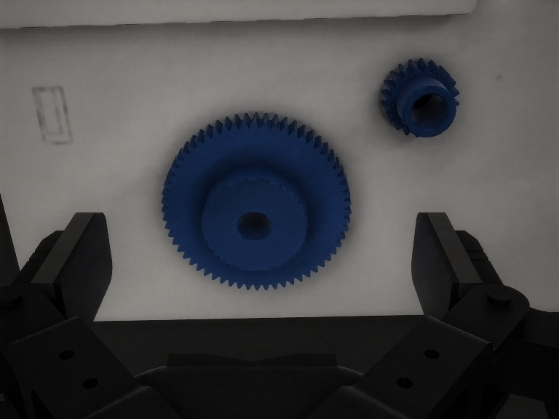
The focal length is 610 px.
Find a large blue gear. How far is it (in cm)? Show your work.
Location: (314, 190)
Edges: (161, 209), (350, 193)
Span in pixels = √((350 - 161)² + (209 - 193)²) = 190 px
Physical span ≈ 6.2 cm
Depth = focal length · physical span / span in pixels = 610 · 6.2 / 190 = 19.9 cm
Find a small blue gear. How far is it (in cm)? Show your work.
Location: (421, 80)
Edges: (393, 123), (448, 73)
Span in pixels = √((448 - 393)² + (123 - 73)²) = 74 px
Physical span ≈ 2.2 cm
Depth = focal length · physical span / span in pixels = 610 · 2.2 / 74 = 18.1 cm
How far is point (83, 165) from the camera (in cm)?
20.6
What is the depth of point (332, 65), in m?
0.190
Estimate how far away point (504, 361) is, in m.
0.125
